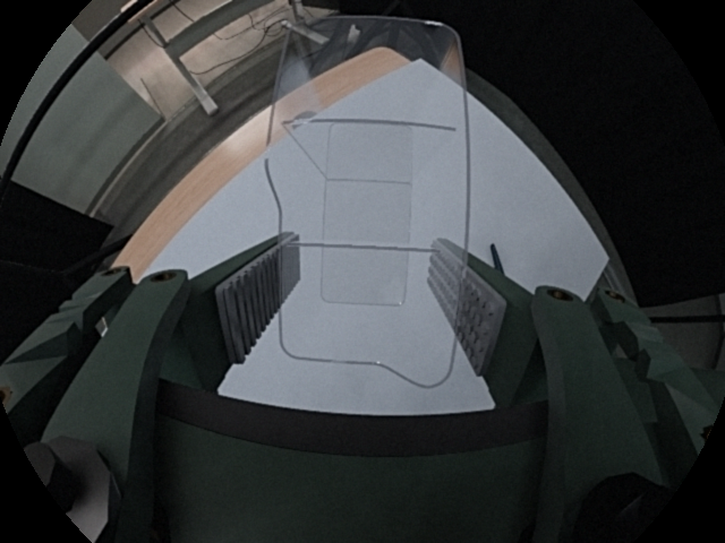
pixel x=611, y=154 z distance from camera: 71 centimetres
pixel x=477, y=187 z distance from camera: 34 centimetres
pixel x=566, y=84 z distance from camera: 69 centimetres
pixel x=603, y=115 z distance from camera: 63 centimetres
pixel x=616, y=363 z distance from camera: 33 centimetres
